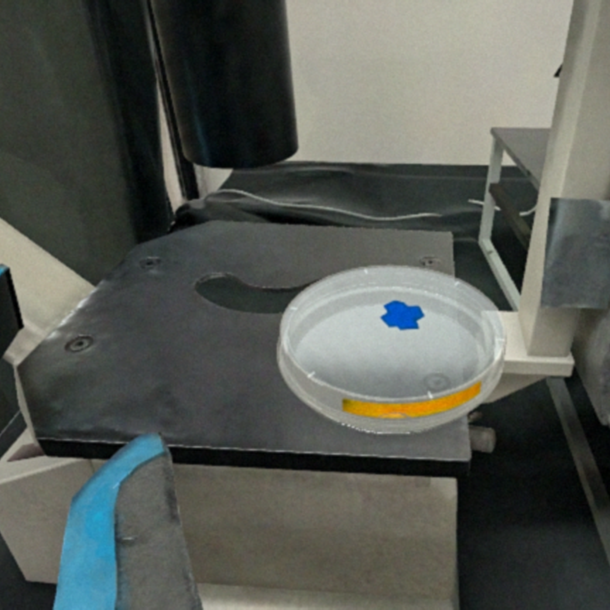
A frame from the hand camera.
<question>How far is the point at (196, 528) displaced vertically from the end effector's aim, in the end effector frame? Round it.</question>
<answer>13 centimeters down.</answer>
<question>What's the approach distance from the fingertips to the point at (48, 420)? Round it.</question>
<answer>4 centimeters.</answer>
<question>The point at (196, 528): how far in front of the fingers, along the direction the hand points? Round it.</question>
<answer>9 centimeters.</answer>
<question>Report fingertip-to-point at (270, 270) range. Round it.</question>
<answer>17 centimeters.</answer>
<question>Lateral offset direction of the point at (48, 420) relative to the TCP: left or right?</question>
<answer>Left.</answer>
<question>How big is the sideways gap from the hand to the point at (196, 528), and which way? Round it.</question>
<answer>11 centimeters left.</answer>
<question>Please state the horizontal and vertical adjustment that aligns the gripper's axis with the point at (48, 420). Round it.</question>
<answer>13 centimeters left and 2 centimeters down.</answer>
